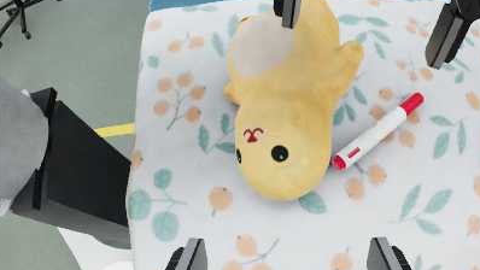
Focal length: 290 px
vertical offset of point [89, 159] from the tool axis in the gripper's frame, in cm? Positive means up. -4.7
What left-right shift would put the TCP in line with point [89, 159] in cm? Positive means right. -30.5
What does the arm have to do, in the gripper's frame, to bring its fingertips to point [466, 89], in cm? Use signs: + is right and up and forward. (+25.0, +6.3, +22.3)
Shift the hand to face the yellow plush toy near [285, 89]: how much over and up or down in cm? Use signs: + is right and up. (+0.0, +6.8)
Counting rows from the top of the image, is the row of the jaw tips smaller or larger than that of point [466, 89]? larger
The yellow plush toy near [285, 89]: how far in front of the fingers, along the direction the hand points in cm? 10.2
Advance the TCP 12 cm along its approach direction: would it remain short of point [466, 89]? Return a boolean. true
